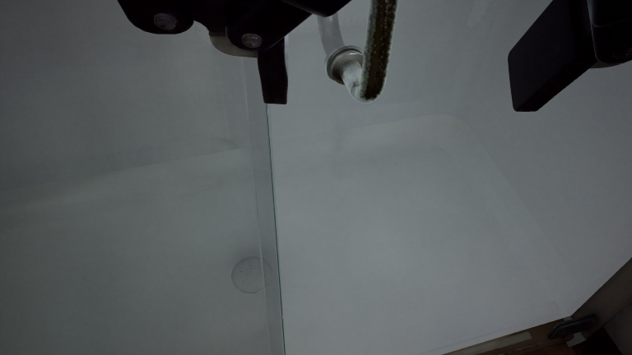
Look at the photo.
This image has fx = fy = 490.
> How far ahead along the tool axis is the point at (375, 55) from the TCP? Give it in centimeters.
13.7 cm
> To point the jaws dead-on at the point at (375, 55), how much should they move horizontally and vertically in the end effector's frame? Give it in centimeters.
1.8 cm to the right, 9.2 cm up
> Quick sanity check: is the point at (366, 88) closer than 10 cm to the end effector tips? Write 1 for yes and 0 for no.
0
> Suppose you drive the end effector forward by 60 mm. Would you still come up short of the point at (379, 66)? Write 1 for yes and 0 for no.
1
